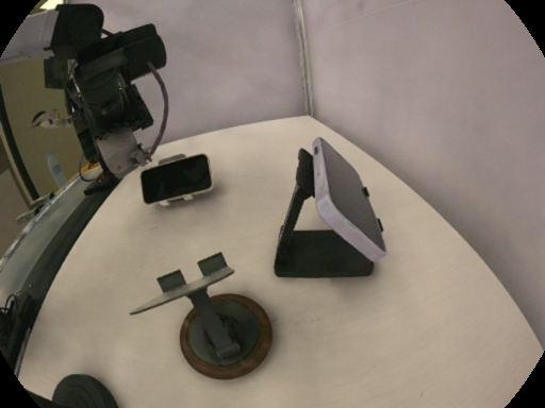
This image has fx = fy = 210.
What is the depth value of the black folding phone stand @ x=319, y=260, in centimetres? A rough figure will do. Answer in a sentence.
The black folding phone stand @ x=319, y=260 is at a depth of 23 cm.
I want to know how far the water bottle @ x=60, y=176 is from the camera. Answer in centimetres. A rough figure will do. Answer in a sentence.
In camera coordinates, the water bottle @ x=60, y=176 has a depth of 68 cm.
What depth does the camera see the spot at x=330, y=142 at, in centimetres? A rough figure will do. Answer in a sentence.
The distance between the camera and the spot at x=330, y=142 comes out to 56 cm.
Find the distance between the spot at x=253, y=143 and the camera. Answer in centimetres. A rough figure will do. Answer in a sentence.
Seen from the camera, the spot at x=253, y=143 lies at a depth of 62 cm.
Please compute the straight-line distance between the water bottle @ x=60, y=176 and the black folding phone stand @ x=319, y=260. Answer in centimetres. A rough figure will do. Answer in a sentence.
The segment joining the water bottle @ x=60, y=176 and the black folding phone stand @ x=319, y=260 has a length of 121 cm.
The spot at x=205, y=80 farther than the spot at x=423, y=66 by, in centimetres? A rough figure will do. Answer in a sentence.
From the camera, the spot at x=205, y=80 is more distant than the spot at x=423, y=66 by 52 cm.
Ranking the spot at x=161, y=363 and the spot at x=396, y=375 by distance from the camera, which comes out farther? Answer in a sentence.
For the spot at x=161, y=363 versus the spot at x=396, y=375, the deeper object is the spot at x=161, y=363.
